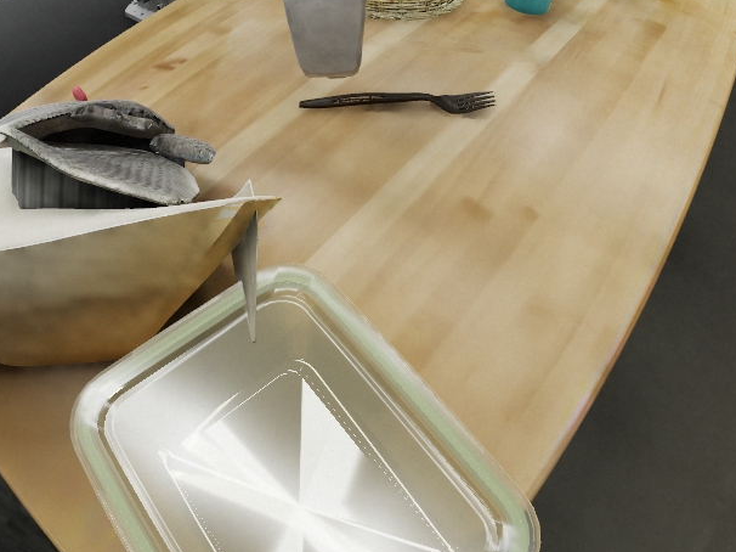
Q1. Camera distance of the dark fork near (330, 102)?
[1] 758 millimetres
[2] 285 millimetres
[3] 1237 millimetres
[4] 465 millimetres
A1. 4

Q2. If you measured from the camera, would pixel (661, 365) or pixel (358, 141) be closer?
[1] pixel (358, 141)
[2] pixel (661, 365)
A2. 1

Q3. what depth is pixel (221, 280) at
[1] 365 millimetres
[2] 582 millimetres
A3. 1

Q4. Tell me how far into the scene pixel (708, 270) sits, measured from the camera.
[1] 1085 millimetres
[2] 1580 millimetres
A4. 2

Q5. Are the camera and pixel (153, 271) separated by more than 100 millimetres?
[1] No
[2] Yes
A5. 2

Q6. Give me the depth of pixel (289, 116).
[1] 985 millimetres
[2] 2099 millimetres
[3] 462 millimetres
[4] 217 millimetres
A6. 3

